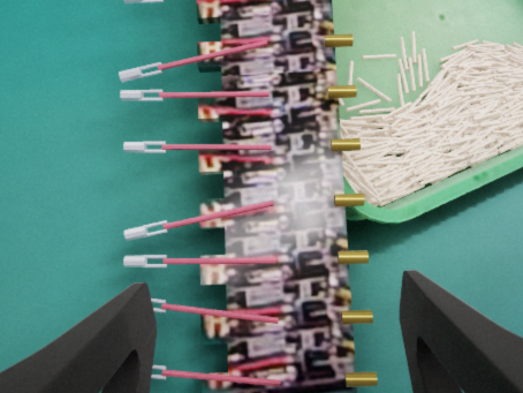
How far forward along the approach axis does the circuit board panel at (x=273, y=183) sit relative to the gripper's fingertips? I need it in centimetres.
3.9 centimetres
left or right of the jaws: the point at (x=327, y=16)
right
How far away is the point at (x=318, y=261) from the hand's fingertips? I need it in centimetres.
2.8 centimetres
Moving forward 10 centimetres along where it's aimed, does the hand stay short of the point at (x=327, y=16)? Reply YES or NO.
NO
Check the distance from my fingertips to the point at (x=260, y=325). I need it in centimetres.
2.6 centimetres
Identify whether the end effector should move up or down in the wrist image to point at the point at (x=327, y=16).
up
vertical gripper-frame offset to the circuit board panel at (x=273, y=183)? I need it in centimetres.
up: 0.8 centimetres
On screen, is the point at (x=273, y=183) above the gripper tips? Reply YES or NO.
YES
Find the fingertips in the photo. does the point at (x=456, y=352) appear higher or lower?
lower
